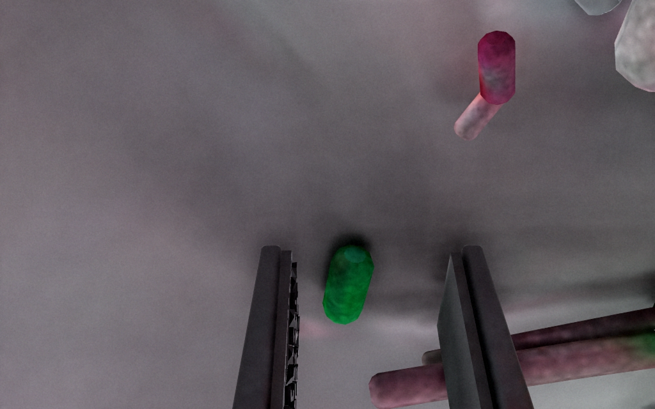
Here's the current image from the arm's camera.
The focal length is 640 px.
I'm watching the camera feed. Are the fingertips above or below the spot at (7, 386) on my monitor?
above

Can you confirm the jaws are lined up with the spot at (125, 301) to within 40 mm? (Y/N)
N

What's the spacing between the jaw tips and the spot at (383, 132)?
36 mm

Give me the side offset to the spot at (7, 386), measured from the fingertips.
99 mm to the left

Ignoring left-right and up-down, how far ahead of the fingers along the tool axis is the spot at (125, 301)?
9 mm

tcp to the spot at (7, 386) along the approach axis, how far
10 mm

